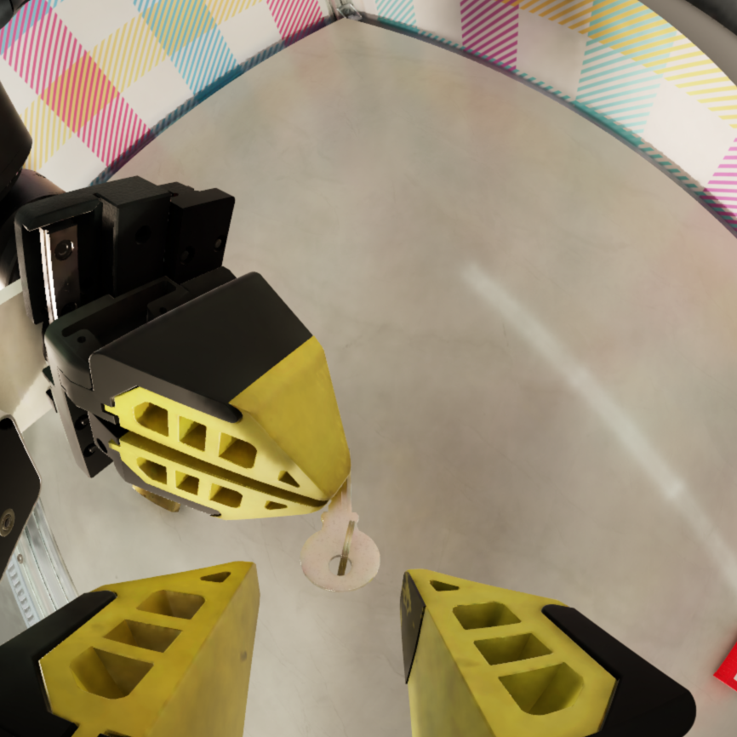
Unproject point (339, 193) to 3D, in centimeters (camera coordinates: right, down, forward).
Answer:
(-2.6, -15.9, 34.2)

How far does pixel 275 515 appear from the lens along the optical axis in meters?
0.11

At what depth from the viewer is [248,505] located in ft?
0.35

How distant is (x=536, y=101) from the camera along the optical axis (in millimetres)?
338

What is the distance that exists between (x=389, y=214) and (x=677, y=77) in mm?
317

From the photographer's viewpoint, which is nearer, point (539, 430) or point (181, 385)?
point (181, 385)

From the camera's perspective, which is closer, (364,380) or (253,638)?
(253,638)

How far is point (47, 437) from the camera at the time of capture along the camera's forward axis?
1.094 ft

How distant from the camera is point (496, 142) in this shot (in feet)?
1.08

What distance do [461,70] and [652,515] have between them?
482mm

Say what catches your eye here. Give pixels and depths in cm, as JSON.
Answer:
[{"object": "small key", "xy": [321, 552], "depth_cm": 9.3}]

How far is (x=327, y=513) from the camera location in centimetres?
10.2

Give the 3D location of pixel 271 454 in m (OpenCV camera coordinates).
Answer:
(-0.023, 0.020, 0.091)

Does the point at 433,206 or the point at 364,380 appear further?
the point at 433,206

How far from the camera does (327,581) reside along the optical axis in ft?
0.29

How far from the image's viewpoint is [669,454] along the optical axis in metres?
0.23

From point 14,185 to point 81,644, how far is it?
0.18m

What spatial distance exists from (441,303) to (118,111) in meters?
0.54
